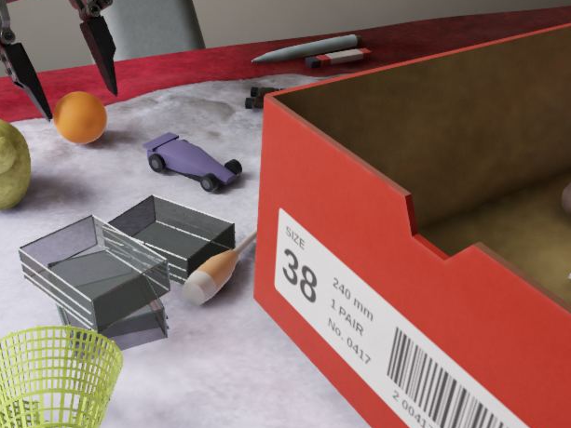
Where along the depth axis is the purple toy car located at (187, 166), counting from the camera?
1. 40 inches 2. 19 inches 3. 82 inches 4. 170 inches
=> 2
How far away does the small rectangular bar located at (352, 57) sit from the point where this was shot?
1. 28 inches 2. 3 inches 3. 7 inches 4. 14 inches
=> 1
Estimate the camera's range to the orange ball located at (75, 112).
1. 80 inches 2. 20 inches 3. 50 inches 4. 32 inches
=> 2
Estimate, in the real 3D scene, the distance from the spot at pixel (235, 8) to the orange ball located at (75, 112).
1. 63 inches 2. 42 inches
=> 1
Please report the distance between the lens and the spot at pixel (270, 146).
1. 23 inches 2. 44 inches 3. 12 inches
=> 3
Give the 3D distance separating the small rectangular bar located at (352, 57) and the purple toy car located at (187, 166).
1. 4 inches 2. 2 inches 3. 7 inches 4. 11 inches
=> 4
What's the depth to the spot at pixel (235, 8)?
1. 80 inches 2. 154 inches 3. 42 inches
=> 1
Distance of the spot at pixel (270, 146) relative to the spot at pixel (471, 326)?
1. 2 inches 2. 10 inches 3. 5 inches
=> 3
